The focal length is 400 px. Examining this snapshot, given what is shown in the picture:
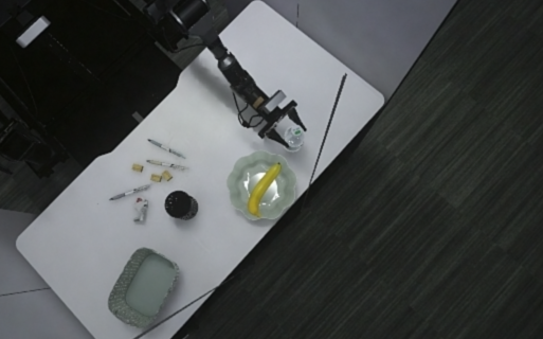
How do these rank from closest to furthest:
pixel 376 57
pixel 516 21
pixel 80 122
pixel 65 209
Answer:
pixel 376 57, pixel 65 209, pixel 80 122, pixel 516 21

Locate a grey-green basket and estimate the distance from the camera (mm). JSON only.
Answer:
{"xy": [141, 286], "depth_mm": 1231}

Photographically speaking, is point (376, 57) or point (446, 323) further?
point (446, 323)

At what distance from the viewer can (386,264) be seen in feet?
6.396

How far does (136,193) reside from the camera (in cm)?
129.5

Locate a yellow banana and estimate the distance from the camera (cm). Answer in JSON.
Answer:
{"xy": [270, 175], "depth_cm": 124.7}

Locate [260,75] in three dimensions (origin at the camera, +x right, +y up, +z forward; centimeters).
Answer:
(-3.8, 32.2, 136.6)

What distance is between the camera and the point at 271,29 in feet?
4.597

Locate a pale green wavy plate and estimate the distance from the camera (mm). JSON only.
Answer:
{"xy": [270, 209], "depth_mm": 1260}

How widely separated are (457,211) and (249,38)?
1326mm

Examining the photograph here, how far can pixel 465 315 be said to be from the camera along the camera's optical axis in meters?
1.895

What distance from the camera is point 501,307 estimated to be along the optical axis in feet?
6.226

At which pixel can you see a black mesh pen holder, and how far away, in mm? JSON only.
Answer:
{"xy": [187, 208], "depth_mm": 1277}

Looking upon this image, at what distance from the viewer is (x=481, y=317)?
74.46 inches

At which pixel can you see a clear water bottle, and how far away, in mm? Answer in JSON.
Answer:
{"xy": [292, 147], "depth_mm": 1185}

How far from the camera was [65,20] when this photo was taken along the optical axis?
143.8 centimetres

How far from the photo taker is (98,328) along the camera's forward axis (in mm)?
1211

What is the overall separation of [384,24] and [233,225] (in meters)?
0.724

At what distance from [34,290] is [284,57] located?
109.7 cm

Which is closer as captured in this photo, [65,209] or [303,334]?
[65,209]

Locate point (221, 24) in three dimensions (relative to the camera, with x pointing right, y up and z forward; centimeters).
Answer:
(-28.4, 82.0, 223.8)

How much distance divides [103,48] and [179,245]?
0.767m
